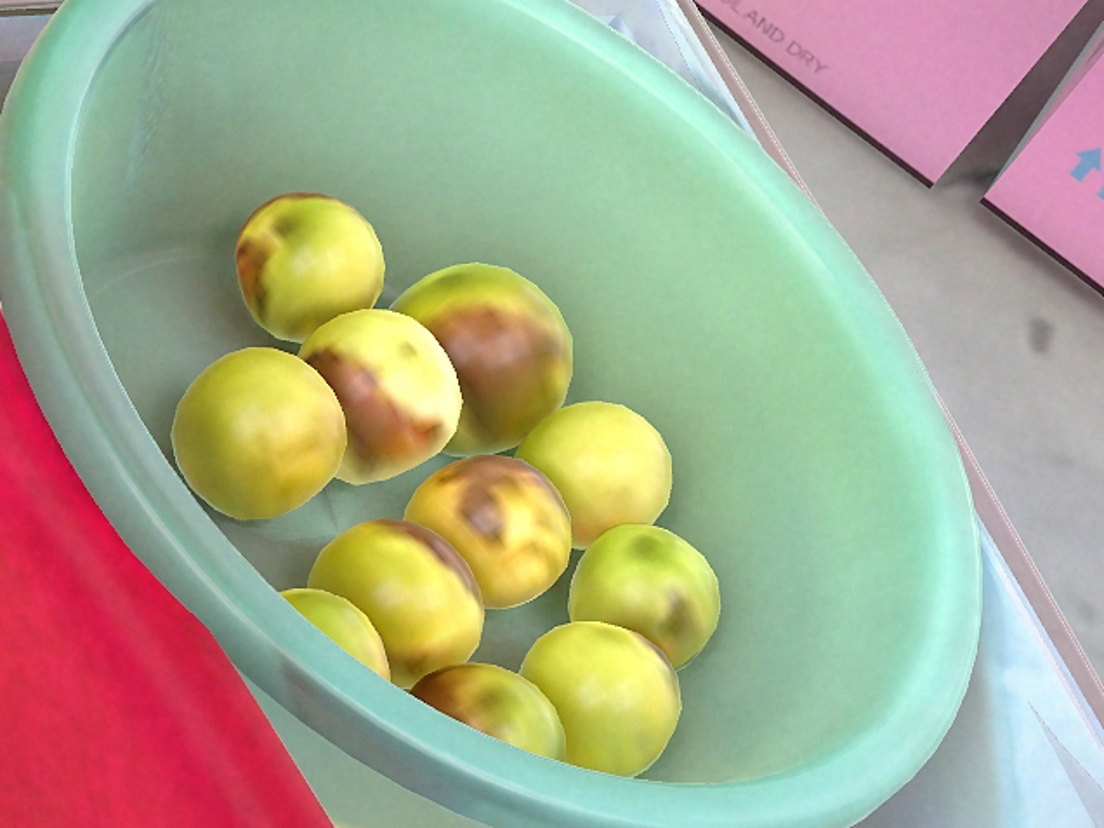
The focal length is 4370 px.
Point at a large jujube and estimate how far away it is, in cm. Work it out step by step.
Pixel: (273, 422)
Edge pixels: (197, 494), (319, 373)
Size in the image = √((319 − 197)² + (494 − 373)²) = 172 px
Physical size ≈ 4.3 cm
Distance = focal length × physical size ÷ size in the image = 4370 × 4.3 ÷ 172 = 109.2 cm
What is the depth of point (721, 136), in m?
1.18
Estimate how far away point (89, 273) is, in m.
1.13
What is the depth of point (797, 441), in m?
1.16
